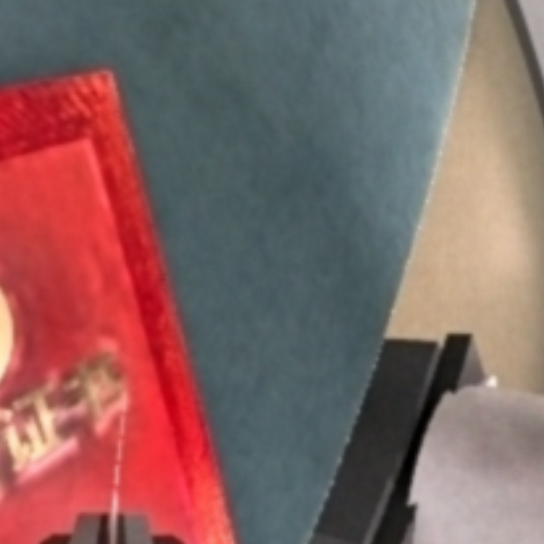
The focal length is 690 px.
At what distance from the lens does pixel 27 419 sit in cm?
16.2

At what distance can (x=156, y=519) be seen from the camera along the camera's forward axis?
20.0cm

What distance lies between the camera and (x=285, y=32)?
28.5cm

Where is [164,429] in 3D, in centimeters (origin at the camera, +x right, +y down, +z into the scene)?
(-3.2, 4.8, 20.4)

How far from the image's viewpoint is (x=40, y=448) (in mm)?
165

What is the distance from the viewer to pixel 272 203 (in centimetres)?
27.0

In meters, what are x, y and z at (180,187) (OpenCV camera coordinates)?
(-0.030, -0.028, 0.226)

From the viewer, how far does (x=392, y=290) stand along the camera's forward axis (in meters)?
0.363

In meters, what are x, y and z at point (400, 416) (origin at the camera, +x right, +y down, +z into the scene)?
(0.077, 0.083, 0.396)

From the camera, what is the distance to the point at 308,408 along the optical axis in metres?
0.291

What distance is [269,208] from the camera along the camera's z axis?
269 mm

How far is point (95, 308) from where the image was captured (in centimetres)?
18.3
